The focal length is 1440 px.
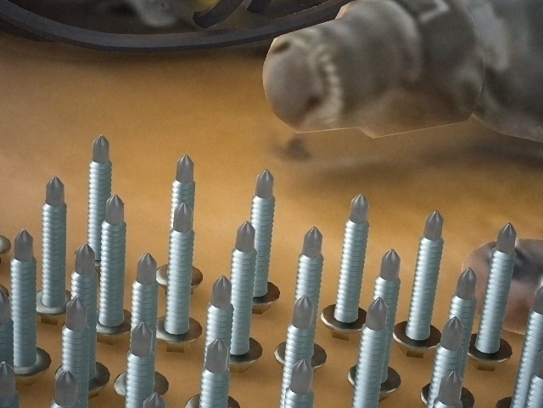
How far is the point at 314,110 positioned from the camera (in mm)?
455

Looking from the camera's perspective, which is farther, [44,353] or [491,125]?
[491,125]

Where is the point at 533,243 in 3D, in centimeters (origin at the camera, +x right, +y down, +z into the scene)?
(7.8, 1.2, 43.0)

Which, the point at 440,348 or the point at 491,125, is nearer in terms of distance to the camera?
the point at 440,348

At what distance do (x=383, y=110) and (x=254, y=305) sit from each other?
96mm

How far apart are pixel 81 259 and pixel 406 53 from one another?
0.514ft

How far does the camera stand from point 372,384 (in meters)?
0.34

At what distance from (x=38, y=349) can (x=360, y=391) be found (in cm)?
8.6

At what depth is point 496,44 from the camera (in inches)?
18.72

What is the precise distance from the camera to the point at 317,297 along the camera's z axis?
0.37 metres

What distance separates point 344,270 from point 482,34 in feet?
0.41

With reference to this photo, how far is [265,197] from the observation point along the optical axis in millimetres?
388

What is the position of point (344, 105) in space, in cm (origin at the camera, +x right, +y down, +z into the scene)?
(2.3, -3.1, 45.9)

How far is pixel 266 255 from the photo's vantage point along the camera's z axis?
15.63 inches

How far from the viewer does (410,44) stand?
46.0cm

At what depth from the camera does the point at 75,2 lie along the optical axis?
0.57 metres

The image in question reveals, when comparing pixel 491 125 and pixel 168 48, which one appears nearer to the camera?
pixel 491 125

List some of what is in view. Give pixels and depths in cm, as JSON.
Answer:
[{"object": "screw", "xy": [211, 378], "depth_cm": 31.7}]
